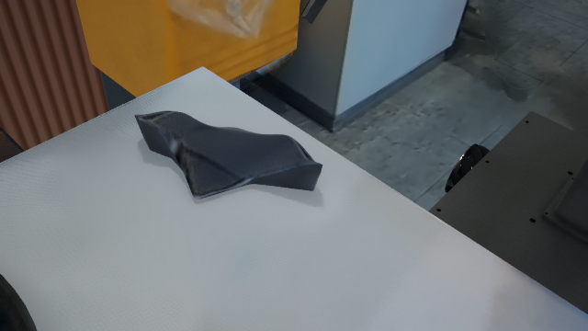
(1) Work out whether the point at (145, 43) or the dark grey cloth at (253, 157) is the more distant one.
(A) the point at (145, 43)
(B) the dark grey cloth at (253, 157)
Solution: A
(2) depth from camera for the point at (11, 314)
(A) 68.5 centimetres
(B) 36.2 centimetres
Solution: B
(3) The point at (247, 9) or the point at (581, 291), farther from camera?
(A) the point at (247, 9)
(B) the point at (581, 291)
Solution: A
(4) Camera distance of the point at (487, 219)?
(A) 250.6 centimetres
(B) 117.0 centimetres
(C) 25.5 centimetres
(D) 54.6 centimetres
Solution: B
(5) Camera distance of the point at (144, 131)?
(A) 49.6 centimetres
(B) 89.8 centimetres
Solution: A
